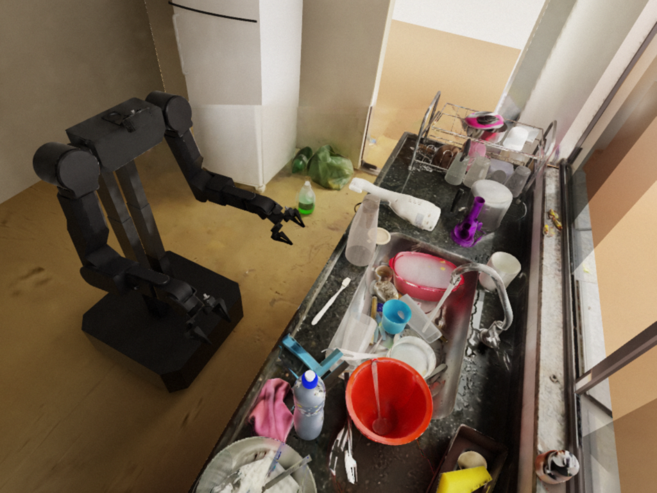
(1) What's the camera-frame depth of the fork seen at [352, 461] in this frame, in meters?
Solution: 0.79 meters, roughly.
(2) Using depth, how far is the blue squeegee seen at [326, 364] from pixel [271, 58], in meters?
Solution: The distance is about 2.20 meters.
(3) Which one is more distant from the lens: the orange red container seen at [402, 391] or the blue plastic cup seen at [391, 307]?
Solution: The farther one is the blue plastic cup.
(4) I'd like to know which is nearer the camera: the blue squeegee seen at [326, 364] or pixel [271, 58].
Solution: I'd say the blue squeegee seen at [326, 364].
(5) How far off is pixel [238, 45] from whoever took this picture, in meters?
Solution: 2.31 meters from the camera.
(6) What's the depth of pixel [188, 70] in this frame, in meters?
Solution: 2.54 meters.
